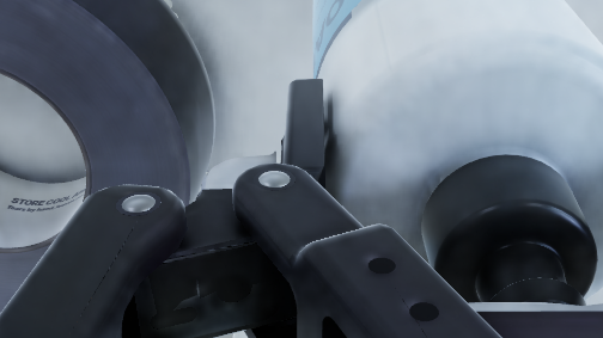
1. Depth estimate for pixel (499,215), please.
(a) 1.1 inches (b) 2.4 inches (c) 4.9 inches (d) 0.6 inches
c
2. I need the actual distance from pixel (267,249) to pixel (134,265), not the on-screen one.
0.7 inches.
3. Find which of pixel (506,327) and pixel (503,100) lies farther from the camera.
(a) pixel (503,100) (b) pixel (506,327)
a
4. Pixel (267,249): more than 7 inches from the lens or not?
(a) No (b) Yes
a
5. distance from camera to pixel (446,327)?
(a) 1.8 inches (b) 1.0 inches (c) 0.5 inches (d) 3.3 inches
d
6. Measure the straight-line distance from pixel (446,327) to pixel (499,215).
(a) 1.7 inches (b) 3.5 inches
a
